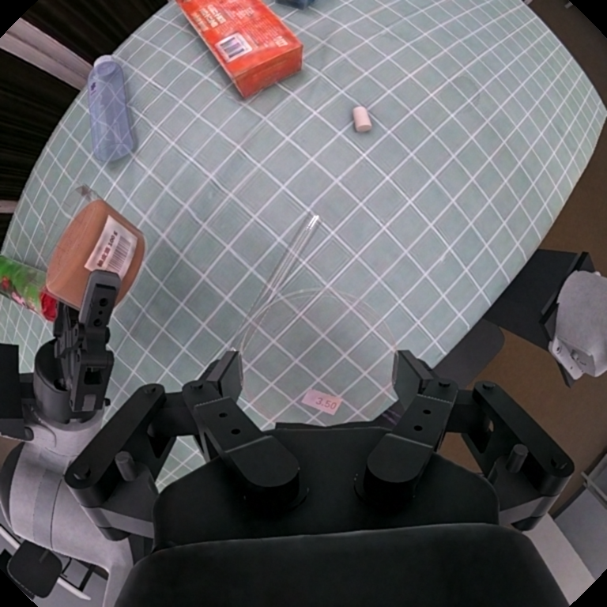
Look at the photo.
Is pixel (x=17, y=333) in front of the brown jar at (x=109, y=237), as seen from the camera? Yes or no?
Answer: No.
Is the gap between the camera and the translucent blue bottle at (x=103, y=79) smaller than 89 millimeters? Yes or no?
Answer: No.
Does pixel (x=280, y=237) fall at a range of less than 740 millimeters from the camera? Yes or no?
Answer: Yes.
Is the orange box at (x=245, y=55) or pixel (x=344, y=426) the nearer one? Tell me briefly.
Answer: Should be pixel (x=344, y=426).
